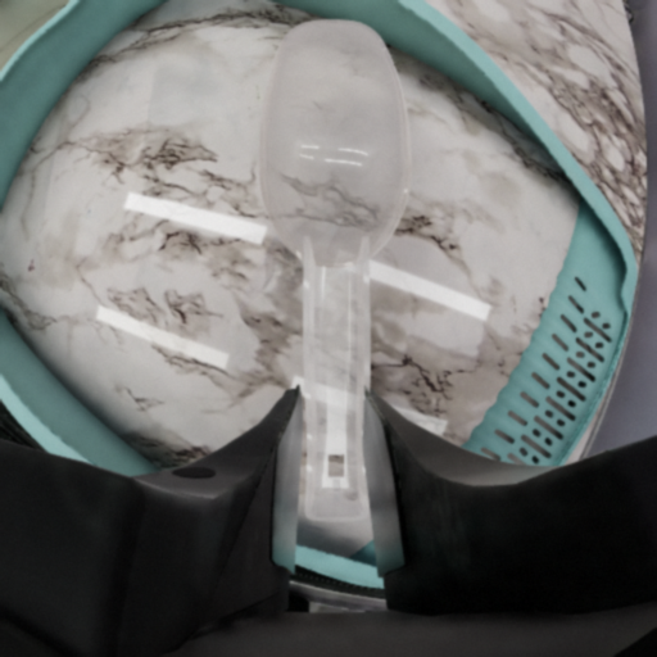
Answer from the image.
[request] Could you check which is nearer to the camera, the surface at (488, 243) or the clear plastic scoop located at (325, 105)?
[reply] The clear plastic scoop located at (325, 105).
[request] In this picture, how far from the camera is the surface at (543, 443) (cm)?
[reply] Around 17.0 cm.
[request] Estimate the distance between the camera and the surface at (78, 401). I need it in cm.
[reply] Around 17.4 cm.
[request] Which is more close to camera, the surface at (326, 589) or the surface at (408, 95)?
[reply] The surface at (408, 95).
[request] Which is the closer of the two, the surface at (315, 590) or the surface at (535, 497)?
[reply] The surface at (535, 497).
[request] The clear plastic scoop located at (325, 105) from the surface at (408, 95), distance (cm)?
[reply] Around 11.4 cm.
